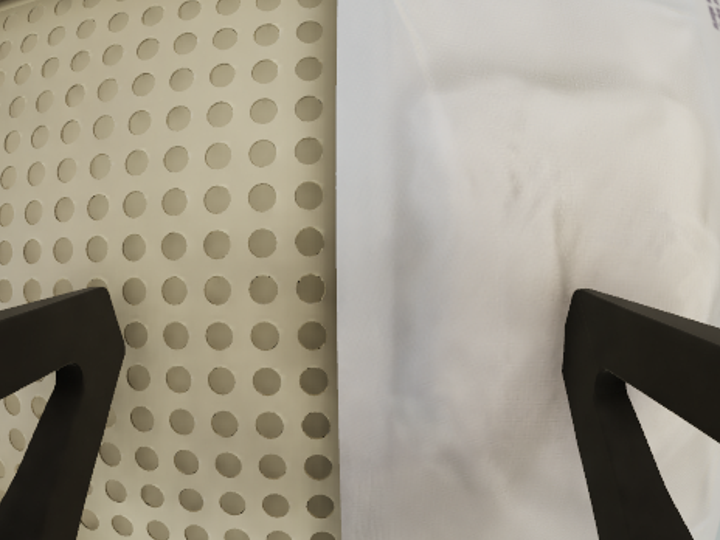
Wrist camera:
Before grasping the surface at 432,56, does the gripper need to go left? Yes or no? No.
How does the arm need to move the fingertips, in the gripper frame, to reach the surface at 495,64? Give it in cm. A rough figure will do. Say it as you would aloud. Right: three centimetres, up: four centimetres, forward: three centimetres.
How far left or right should I steer the arm to line up with the surface at 233,388? Give it in cm. A rough figure will do. Say it as you would aloud. Left: two centimetres.
Vertically, in the gripper's view, how far is the surface at 432,56 from the jaws' center line? Give it in cm. A rough figure will do. Say it as you would aloud. Up: four centimetres.
